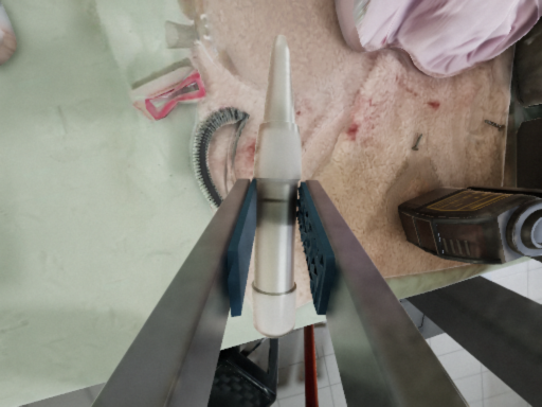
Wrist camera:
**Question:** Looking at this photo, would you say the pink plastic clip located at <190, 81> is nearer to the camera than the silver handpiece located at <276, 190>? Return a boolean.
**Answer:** false

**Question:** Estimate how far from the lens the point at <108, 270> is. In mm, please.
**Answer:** 260 millimetres

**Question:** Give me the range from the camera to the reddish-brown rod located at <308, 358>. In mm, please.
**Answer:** 798 millimetres

